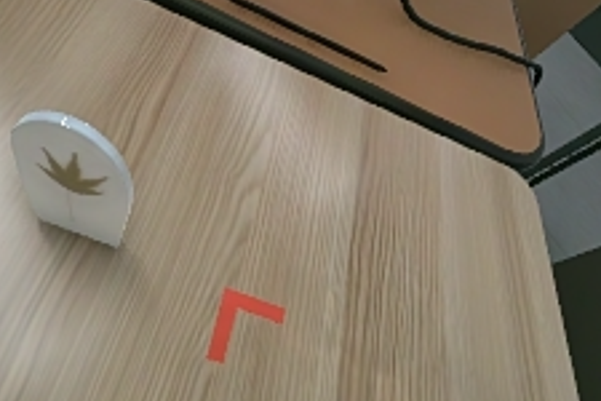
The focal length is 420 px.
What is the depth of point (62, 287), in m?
0.23
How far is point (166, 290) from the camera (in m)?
0.25
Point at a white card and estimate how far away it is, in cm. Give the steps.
Position in the image: (57, 169)
Endpoints: (13, 152), (133, 196)
Size in the image = sqrt((133 - 13)^2 + (196 - 152)^2) = 128 px
Actual size ≈ 5.8 cm
Distance from the camera = focal length * actual size / size in the image = 420 * 5.8 / 128 = 19.0 cm
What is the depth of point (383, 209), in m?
0.34
